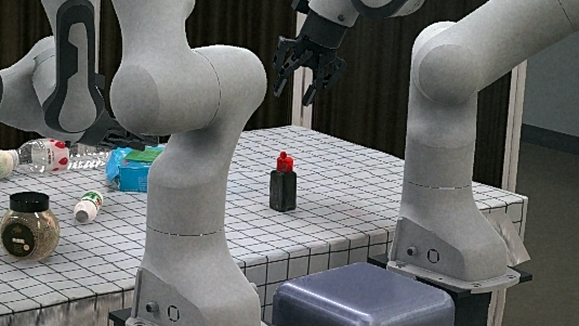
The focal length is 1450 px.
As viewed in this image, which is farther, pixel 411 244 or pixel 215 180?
pixel 411 244

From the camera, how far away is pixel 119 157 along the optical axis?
9.025 feet

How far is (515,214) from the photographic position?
2.79 m

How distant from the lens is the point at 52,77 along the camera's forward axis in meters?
2.34

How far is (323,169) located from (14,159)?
0.62 meters

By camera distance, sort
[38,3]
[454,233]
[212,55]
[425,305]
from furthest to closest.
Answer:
[38,3] > [454,233] > [425,305] > [212,55]

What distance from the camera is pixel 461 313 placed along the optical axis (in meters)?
2.35

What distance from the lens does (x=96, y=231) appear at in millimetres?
2443

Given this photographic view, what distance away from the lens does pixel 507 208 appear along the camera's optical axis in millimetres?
2772

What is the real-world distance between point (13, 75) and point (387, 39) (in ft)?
4.10

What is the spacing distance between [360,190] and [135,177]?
441 millimetres

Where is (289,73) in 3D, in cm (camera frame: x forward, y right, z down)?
(258.6, 0.0, -16.1)

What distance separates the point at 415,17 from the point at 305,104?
844 millimetres

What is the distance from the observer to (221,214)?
200.4cm

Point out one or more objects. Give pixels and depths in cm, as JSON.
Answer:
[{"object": "black bottle", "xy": [286, 192], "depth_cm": 260.1}, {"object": "clear jar", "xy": [22, 239], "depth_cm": 224.8}]

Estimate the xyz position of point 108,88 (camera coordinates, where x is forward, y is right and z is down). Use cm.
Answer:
(347.3, -43.6, -18.0)

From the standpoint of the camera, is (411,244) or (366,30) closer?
(411,244)

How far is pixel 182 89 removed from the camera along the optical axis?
1894mm
